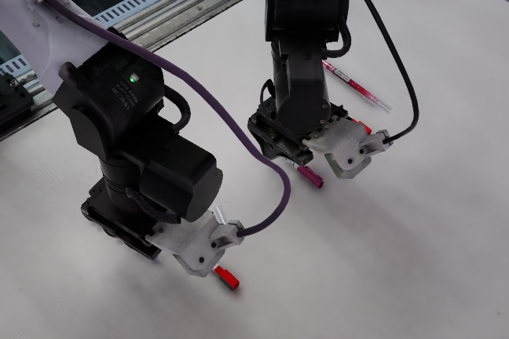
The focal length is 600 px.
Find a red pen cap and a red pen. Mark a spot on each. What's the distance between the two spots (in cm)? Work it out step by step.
Red pen cap: pixel (227, 276), depth ≈ 73.9 cm
Red pen: pixel (368, 96), depth ≈ 92.4 cm
Gap in the image plane ≈ 32.1 cm
Depth gap = 92.4 - 73.9 = 18.5 cm
Distance = √(gap in the image plane² + depth gap²) = √(32.1² + 18.5²) = 37.0 cm
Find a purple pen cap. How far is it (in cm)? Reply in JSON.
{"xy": [306, 174], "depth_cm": 83.6}
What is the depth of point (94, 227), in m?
0.79
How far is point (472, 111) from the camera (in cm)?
93.0
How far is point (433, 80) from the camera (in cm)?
96.6
